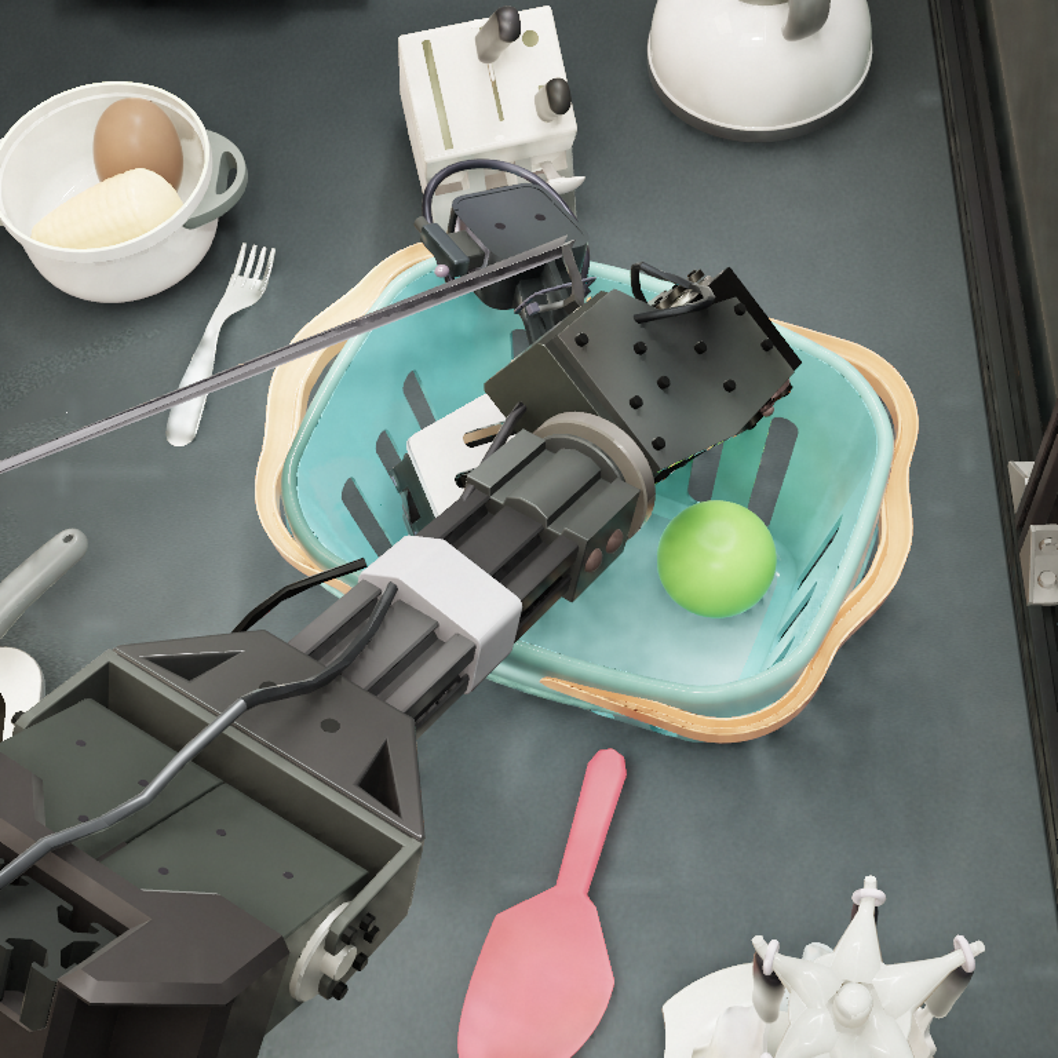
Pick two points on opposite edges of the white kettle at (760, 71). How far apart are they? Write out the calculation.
True size ≈ 12.1 cm
Endpoints: (649, 71), (867, 71)
Size in pixels = 867 − 649 = 218 px
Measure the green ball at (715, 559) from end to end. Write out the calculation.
True size ≈ 5.5 cm
Endpoints: (657, 559), (776, 559)
Size in pixels = 776 − 657 = 119 px
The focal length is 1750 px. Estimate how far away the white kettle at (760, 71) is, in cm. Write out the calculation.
Depth = focal length × true size / size in pixels = 1750 × 12.1 / 218 = 97.1 cm
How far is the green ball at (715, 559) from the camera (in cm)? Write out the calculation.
Depth = focal length × true size / size in pixels = 1750 × 5.5 / 119 = 80.9 cm
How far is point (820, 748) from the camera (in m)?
0.799
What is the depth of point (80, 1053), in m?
0.373
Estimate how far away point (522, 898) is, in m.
0.772
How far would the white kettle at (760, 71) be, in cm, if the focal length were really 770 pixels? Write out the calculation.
Depth = focal length × true size / size in pixels = 770 × 12.1 / 218 = 42.7 cm
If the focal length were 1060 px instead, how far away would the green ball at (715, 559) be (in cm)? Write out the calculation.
Depth = focal length × true size / size in pixels = 1060 × 5.5 / 119 = 49.0 cm
